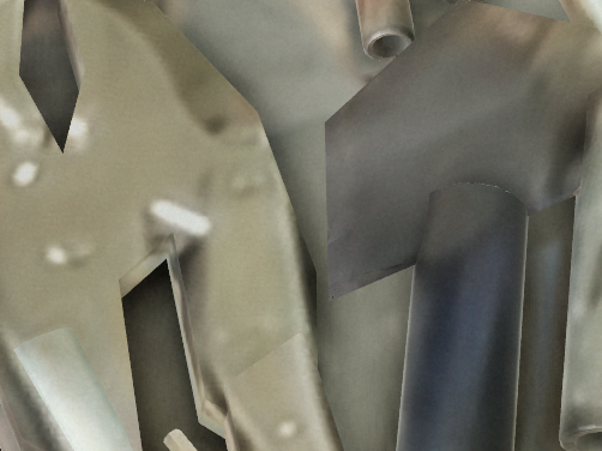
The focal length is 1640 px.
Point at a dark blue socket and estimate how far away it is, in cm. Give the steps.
Position in the image: (469, 446)
Edges: (406, 339), (520, 349)
Size in pixels = √((520 - 406)² + (349 - 339)²) = 114 px
Actual size ≈ 2.3 cm
Depth = focal length · actual size / size in pixels = 1640 · 2.3 / 114 = 33.1 cm
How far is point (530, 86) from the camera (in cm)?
35.0
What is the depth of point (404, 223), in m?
0.334
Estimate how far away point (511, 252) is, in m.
0.329
